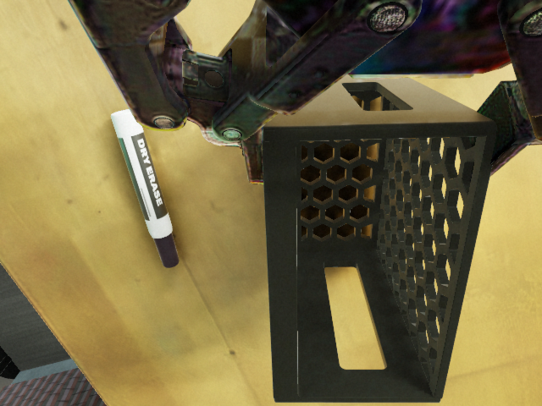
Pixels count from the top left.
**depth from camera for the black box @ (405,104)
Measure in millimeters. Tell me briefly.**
Maybe 164 millimeters.

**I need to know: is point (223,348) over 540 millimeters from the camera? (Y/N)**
N

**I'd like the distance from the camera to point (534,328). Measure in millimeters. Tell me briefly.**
Somewhere near 345 millimeters.

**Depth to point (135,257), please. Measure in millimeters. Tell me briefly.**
Around 319 millimeters.

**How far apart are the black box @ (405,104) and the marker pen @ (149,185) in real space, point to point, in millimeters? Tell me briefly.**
About 180 millimeters apart.

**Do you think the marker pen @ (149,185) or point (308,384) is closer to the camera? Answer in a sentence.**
Point (308,384) is the nearer one.

